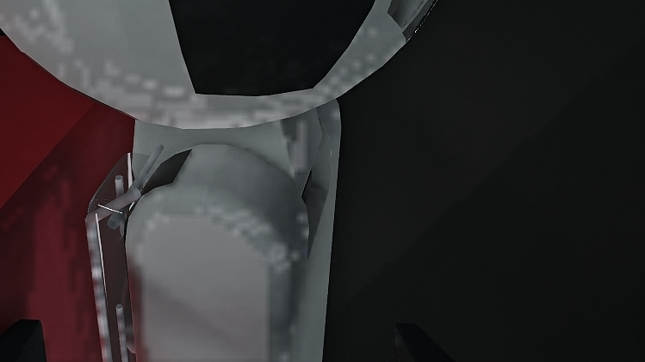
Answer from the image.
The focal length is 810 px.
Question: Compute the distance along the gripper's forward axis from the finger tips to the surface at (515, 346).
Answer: about 46 millimeters

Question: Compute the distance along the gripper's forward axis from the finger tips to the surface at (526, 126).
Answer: about 47 millimeters

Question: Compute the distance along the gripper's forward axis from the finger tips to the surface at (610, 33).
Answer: about 46 millimeters

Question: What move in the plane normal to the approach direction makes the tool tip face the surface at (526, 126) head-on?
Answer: right 55 millimeters / up 8 millimeters

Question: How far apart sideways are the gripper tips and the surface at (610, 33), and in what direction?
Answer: right 66 millimeters

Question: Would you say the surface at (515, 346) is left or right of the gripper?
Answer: right

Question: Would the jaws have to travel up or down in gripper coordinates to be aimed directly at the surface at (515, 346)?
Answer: down

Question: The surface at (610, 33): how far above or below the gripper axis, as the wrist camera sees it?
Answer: up 27 millimeters

